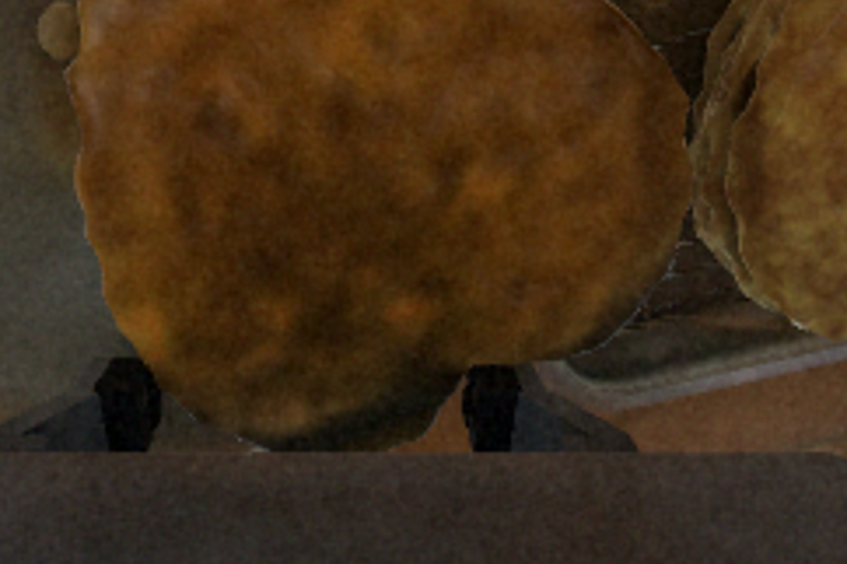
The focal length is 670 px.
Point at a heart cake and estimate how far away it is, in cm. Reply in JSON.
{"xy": [477, 138], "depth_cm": 12.8}
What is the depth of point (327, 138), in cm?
12.9
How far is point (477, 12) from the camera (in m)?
0.120
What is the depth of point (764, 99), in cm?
16.6
